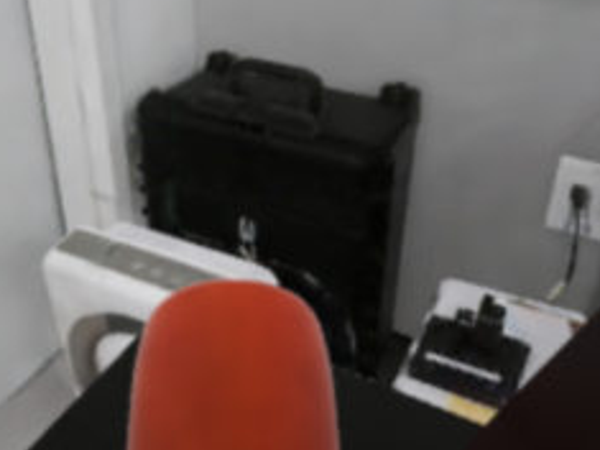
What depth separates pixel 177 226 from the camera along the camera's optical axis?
57.33 inches

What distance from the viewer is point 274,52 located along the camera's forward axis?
1.459 meters

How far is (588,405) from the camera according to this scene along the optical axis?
0.044m

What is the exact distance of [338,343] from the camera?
142.3cm

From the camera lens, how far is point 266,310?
65 mm

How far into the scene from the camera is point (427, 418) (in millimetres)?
285

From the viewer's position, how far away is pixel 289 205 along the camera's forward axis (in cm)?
131.2

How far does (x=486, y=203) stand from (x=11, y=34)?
0.916m

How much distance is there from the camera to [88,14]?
117.8 centimetres

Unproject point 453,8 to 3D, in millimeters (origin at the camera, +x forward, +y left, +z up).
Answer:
(1266, -251, 363)

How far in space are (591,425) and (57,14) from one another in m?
1.280

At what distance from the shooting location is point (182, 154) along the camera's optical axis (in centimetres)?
136.3

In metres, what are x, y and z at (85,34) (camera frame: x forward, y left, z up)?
(1.204, 0.368, 0.327)

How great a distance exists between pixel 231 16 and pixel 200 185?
0.361 meters

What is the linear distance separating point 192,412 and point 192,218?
1383mm

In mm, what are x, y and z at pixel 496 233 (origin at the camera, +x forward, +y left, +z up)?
(1464, -357, -12)

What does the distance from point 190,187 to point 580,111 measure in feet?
2.212
